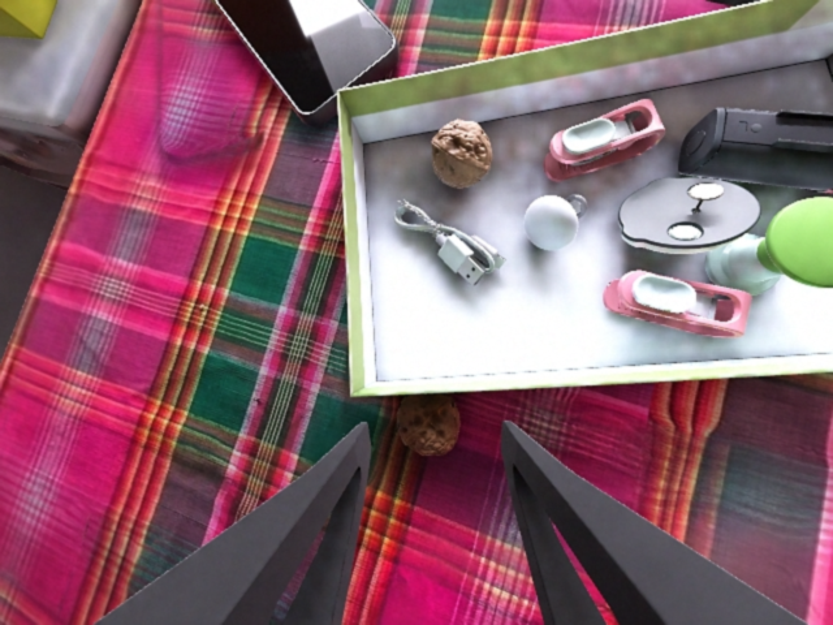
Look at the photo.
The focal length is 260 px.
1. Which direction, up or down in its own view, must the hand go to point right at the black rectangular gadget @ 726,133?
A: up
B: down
A
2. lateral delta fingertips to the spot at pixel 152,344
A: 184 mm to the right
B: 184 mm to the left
B
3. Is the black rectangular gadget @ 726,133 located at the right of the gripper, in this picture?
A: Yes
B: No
A
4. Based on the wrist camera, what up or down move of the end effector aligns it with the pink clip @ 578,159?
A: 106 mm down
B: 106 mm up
B
